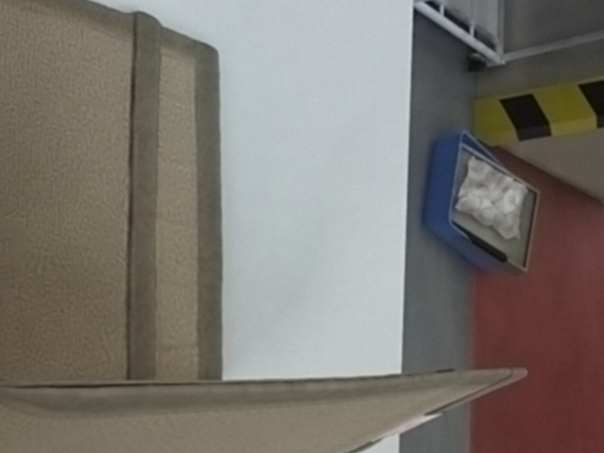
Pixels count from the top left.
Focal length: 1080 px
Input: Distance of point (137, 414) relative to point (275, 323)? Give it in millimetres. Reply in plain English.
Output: It comes to 278 millimetres.
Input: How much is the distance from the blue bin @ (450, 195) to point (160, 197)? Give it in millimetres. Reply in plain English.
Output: About 1723 millimetres apart.
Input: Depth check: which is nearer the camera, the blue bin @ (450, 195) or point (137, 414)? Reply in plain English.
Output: Going with point (137, 414).
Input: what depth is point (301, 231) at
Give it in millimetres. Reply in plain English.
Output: Close to 561 millimetres.
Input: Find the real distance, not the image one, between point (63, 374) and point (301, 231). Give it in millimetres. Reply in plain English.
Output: It comes to 173 millimetres.
